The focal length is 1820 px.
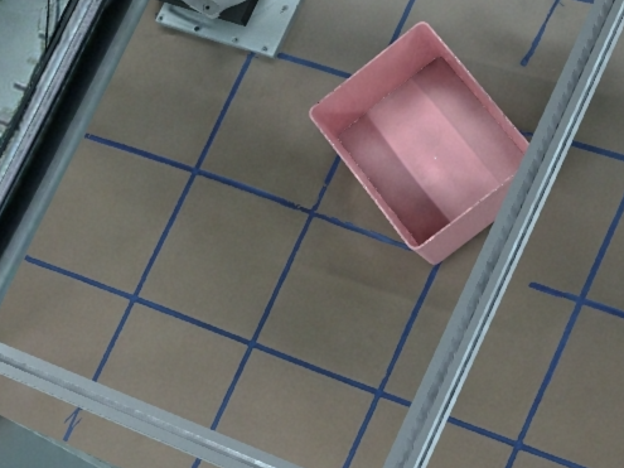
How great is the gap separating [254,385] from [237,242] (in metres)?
0.252

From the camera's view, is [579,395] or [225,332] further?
[225,332]

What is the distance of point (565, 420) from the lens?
2.709 m

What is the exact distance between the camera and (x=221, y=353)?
116.18 inches

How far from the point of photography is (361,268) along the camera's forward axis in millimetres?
2918

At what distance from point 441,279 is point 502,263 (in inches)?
41.75

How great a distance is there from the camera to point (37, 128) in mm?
4128

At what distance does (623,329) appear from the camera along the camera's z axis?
272.8 centimetres

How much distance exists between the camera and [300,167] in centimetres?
302.3

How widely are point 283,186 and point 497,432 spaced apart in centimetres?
57.2

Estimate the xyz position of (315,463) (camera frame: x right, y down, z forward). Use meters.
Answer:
(0.006, 0.355, 2.825)

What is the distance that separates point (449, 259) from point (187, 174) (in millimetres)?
504

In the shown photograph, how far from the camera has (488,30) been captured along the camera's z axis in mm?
2990

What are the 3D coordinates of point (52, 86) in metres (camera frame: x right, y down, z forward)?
(-0.593, -0.337, 4.155)

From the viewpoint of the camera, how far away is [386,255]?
9.547ft

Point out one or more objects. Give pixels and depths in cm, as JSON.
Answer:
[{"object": "pink bin", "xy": [434, 198], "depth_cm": 291.0}]

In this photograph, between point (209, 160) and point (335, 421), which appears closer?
point (335, 421)

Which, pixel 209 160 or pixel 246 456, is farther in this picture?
pixel 209 160
